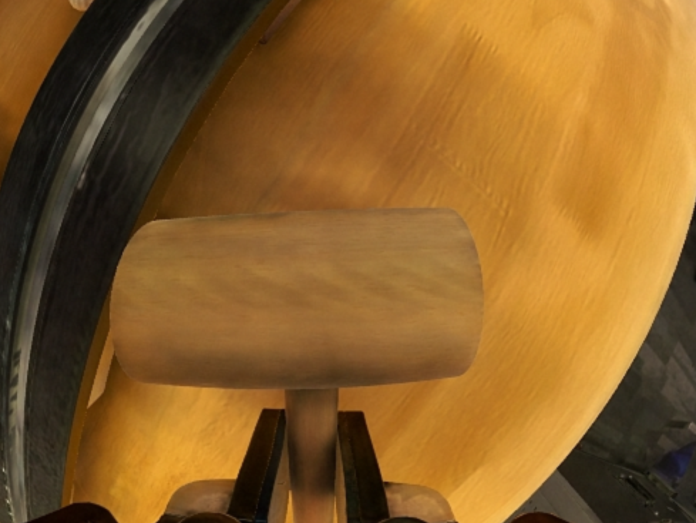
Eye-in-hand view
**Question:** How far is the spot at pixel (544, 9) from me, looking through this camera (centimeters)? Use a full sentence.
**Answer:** In camera coordinates, the spot at pixel (544, 9) has a depth of 13.4 cm.

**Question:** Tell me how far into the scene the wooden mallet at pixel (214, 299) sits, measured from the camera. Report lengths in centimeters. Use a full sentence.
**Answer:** Along the camera's viewing axis, the wooden mallet at pixel (214, 299) is 4.8 cm out.

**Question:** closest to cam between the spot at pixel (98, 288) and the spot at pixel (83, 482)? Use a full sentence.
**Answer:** Checking the spot at pixel (98, 288) against the spot at pixel (83, 482), the one with less depth is the spot at pixel (98, 288).

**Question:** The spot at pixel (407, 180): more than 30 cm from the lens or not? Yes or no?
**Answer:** no

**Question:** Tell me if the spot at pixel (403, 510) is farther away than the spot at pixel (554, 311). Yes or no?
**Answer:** no

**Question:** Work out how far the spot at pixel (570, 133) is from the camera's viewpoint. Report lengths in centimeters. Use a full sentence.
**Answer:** In this image, the depth of the spot at pixel (570, 133) is roughly 14.5 cm.

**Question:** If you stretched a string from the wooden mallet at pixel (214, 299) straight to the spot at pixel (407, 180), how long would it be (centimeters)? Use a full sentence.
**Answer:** The straight-line distance between the wooden mallet at pixel (214, 299) and the spot at pixel (407, 180) is 11.3 cm.

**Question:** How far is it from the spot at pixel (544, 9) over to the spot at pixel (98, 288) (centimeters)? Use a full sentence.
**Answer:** The real-world distance between the spot at pixel (544, 9) and the spot at pixel (98, 288) is approximately 25.4 cm.

